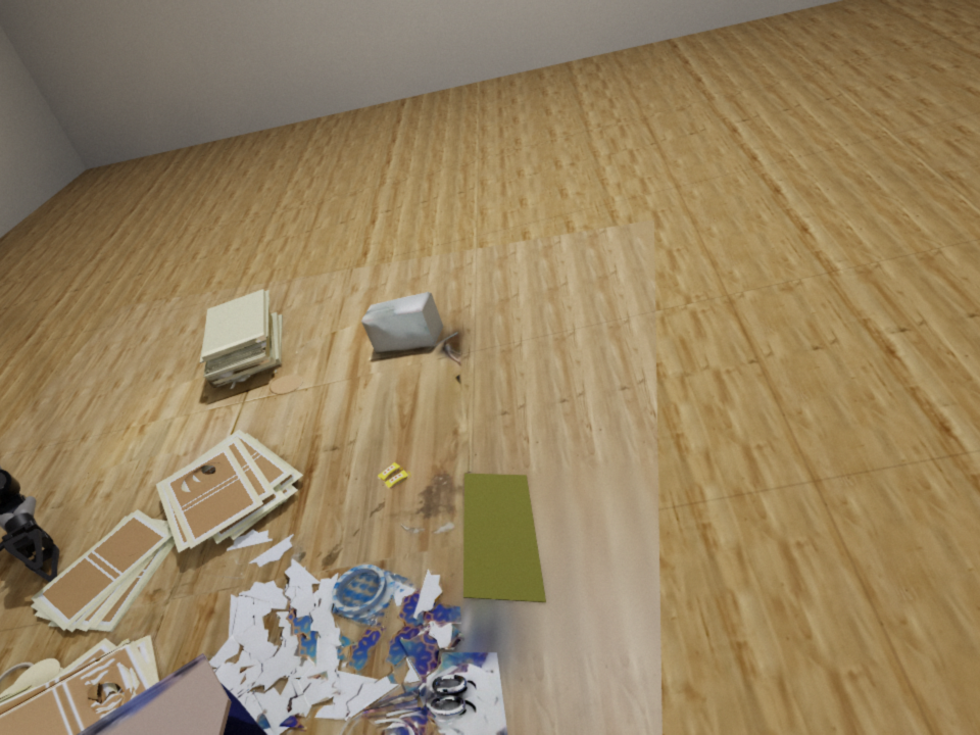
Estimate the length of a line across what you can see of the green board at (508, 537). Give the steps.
Physical span ≈ 13.6 cm
Edge pixels: (463, 537), (535, 537)
Apparent span = 535 - 463 = 72 px
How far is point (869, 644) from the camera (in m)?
1.11
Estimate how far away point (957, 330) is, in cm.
155.7
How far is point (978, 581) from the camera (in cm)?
114.1
